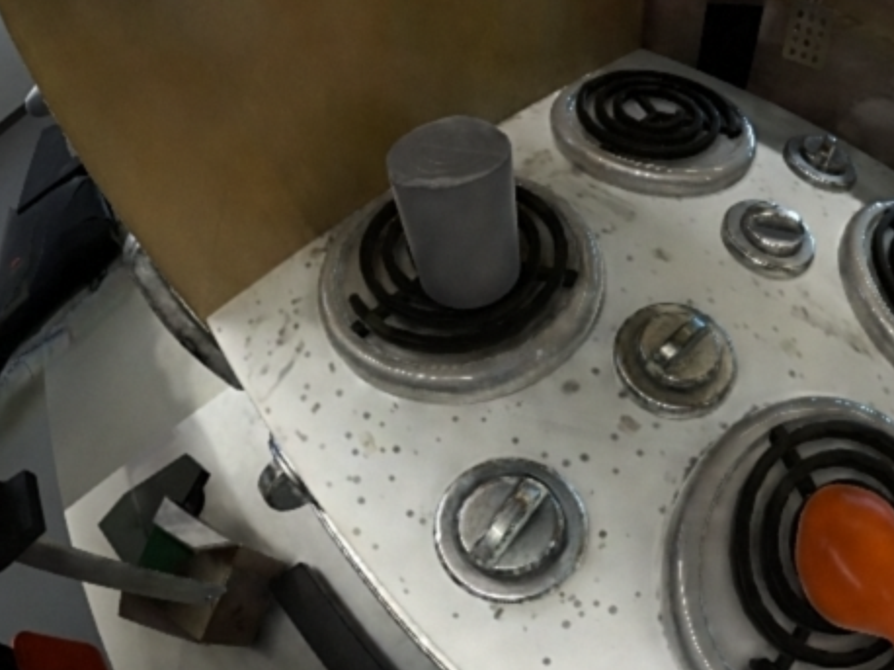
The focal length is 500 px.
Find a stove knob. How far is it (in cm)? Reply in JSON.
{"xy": [506, 508], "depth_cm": 14.4}
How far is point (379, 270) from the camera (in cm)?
23.0
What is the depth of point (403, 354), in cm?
20.0
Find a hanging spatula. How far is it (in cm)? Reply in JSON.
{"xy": [814, 6], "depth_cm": 19.6}
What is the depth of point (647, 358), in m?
0.181
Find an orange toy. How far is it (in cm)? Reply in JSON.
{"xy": [838, 561], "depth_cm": 9.8}
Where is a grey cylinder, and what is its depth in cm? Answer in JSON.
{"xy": [447, 198], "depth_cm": 15.2}
